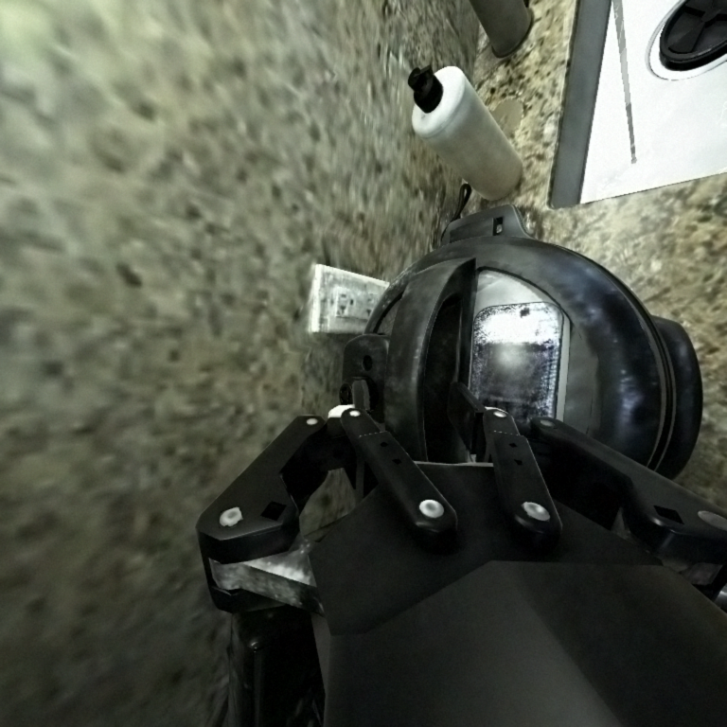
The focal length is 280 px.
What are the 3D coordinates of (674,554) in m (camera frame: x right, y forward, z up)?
(0.078, 0.071, -0.048)

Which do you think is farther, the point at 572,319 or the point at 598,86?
the point at 598,86

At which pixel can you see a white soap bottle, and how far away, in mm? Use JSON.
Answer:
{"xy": [486, 171], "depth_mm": 348}

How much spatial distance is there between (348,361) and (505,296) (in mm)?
149

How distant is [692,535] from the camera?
0.069 meters

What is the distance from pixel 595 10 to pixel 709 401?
53.8 cm

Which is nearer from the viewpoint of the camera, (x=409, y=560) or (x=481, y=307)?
(x=409, y=560)

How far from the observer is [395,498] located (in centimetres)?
7.2

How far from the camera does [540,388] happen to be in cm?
16.6

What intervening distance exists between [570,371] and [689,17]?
602 mm

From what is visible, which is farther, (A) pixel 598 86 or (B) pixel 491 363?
(A) pixel 598 86

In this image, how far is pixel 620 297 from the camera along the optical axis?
14.9 centimetres

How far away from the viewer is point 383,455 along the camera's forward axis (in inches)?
3.39

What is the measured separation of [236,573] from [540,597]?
67mm

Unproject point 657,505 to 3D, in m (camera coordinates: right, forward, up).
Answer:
(0.079, 0.077, -0.039)

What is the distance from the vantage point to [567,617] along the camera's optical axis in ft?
0.105

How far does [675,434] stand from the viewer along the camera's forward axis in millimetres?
170

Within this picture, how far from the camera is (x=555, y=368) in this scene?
16.2 centimetres
